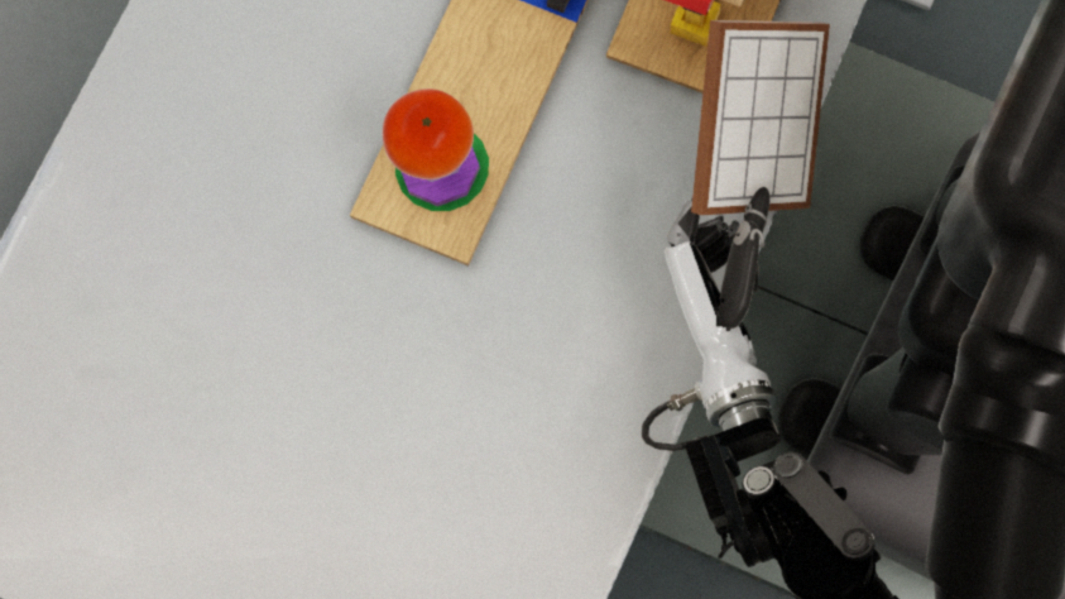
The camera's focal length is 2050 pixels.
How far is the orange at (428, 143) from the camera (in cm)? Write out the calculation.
Actual span ≈ 7.3 cm
Endpoints: (428, 88), (428, 179)
Span in pixels = 179 - 88 = 91 px
Depth = focal length × actual span / span in pixels = 2050 × 7.3 / 91 = 164.5 cm
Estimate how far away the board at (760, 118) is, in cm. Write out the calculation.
Actual span ≈ 13.9 cm
Endpoints: (752, 197), (770, 21)
Span in pixels = √((770 - 752)² + (197 - 21)²) = 177 px
Depth = focal length × actual span / span in pixels = 2050 × 13.9 / 177 = 161.0 cm
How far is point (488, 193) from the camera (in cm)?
174.8
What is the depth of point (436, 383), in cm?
171.1
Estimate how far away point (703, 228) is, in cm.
163.8
